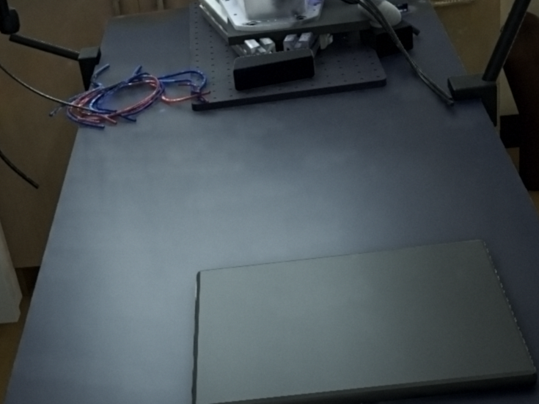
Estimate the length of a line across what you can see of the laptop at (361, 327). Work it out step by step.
Actual size ≈ 32.7 cm
Edge pixels: (193, 345), (512, 312)
Size in the image = √((512 − 193)² + (345 − 312)²) = 321 px
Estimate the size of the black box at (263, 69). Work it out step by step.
Actual size ≈ 12.8 cm
Edge pixels: (233, 75), (314, 61)
Size in the image = √((314 − 233)² + (75 − 61)²) = 82 px
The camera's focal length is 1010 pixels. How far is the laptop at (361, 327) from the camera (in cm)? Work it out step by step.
Depth = focal length × actual size / size in the image = 1010 × 32.7 / 321 = 102.9 cm
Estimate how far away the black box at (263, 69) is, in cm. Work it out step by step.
Depth = focal length × actual size / size in the image = 1010 × 12.8 / 82 = 157.7 cm
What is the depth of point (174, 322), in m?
1.100
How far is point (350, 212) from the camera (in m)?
1.252
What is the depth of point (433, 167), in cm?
132.2
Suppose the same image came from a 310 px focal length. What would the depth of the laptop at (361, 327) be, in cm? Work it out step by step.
Depth = focal length × actual size / size in the image = 310 × 32.7 / 321 = 31.6 cm
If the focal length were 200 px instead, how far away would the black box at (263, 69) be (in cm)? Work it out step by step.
Depth = focal length × actual size / size in the image = 200 × 12.8 / 82 = 31.2 cm
